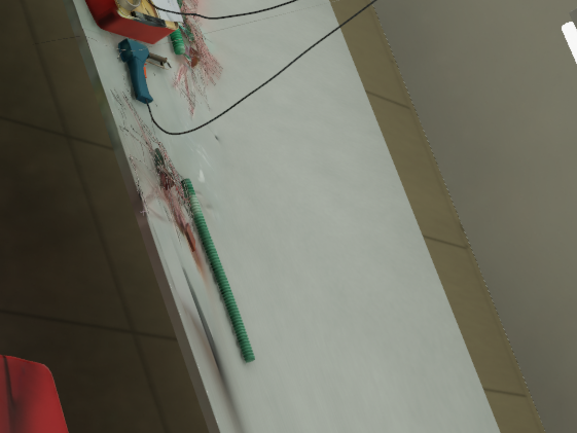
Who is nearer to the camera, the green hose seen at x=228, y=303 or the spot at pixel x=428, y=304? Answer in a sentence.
Of the green hose seen at x=228, y=303 and the spot at pixel x=428, y=304, the shallower in depth is the green hose seen at x=228, y=303.

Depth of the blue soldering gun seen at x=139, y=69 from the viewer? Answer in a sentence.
The blue soldering gun seen at x=139, y=69 is at a depth of 4.61 meters.

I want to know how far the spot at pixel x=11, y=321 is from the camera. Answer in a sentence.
The photo places the spot at pixel x=11, y=321 at a depth of 5.19 meters.

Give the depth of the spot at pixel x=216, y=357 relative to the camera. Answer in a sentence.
The distance between the lens and the spot at pixel x=216, y=357 is 4.34 meters.

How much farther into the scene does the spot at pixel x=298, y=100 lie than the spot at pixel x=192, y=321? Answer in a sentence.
The depth of the spot at pixel x=298, y=100 exceeds that of the spot at pixel x=192, y=321 by 0.97 meters.

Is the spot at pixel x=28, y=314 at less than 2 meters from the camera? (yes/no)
No

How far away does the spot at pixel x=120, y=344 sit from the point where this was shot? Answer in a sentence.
The distance between the lens and the spot at pixel x=120, y=344 is 5.56 meters.

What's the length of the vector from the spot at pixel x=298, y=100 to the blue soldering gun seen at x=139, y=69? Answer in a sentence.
Going straight from the spot at pixel x=298, y=100 to the blue soldering gun seen at x=139, y=69 covers 0.77 meters.

